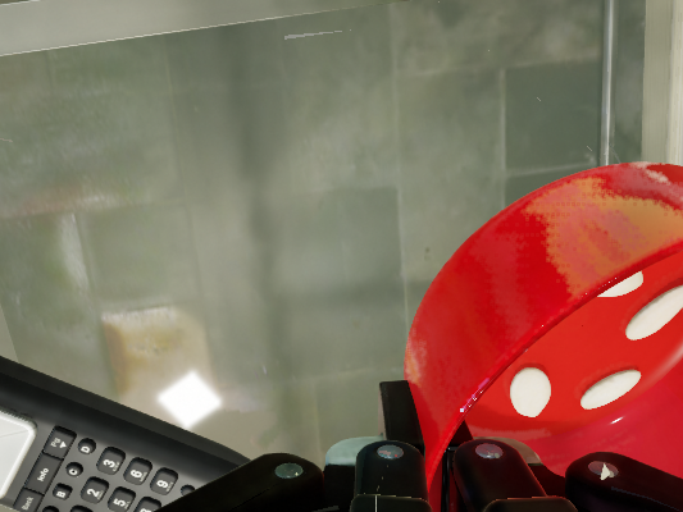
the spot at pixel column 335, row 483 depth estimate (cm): 12.6
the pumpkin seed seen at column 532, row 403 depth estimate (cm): 19.9
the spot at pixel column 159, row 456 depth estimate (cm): 23.9
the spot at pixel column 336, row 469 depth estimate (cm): 13.1
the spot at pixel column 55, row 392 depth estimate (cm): 23.5
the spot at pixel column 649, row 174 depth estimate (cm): 14.7
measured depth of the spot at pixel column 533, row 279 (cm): 13.0
